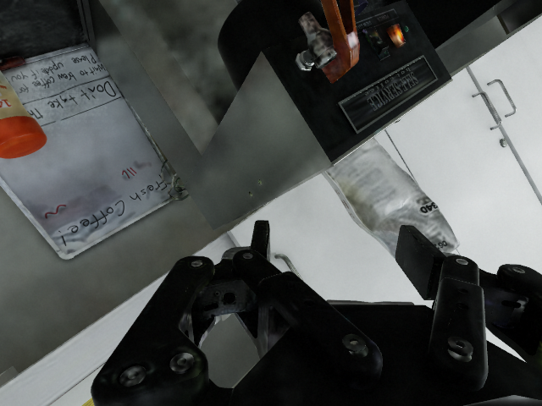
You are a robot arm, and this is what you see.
sensor-to-surface at (127, 64) distance = 0.494 m
the surface at (341, 131) camera range = 0.255 m
the surface at (208, 313) z-depth = 0.113 m
farther of the surface at (113, 294) and the surface at (192, 353) = the surface at (113, 294)
the surface at (146, 108) depth from viewpoint = 0.537 m
